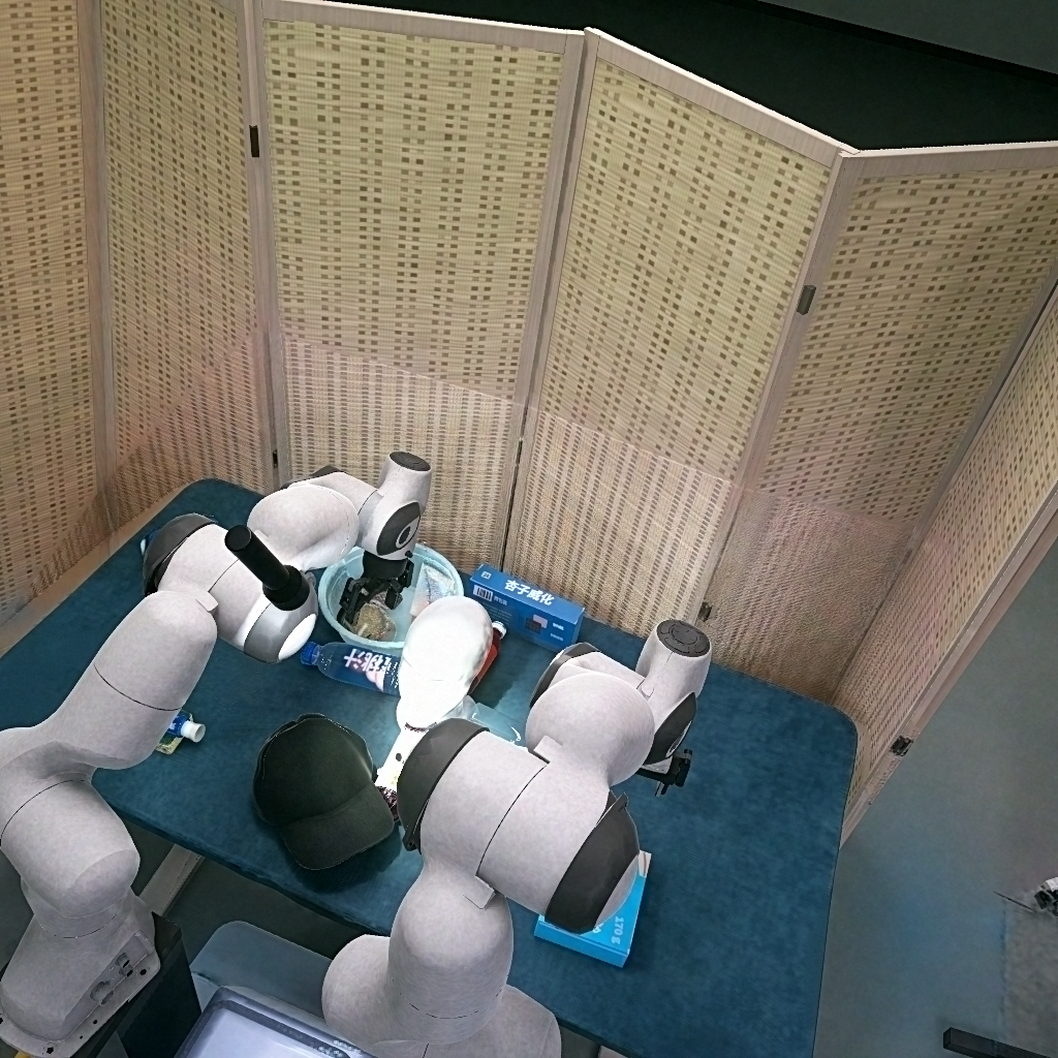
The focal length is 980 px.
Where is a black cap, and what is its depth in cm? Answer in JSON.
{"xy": [330, 779], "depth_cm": 144.4}
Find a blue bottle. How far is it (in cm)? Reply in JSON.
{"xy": [332, 656], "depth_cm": 169.0}
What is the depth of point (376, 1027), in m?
0.94
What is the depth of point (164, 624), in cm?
104.9
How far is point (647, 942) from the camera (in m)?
1.46
